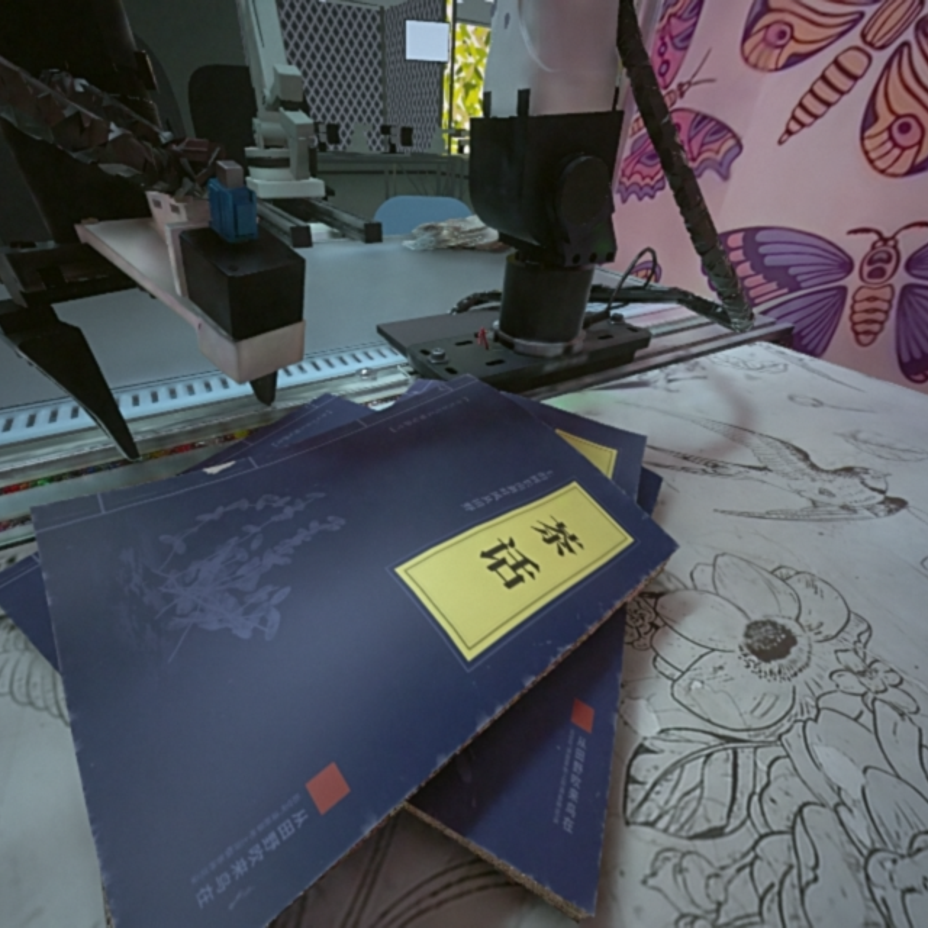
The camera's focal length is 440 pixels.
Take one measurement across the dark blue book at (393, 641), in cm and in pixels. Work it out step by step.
Real size ≈ 18.0 cm
Endpoints: (72, 739), (671, 558)
Size in pixels = √((671 - 72)² + (739 - 558)²) = 626 px
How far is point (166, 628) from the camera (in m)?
0.113
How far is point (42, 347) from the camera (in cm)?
16.8
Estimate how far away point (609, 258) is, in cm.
28.2
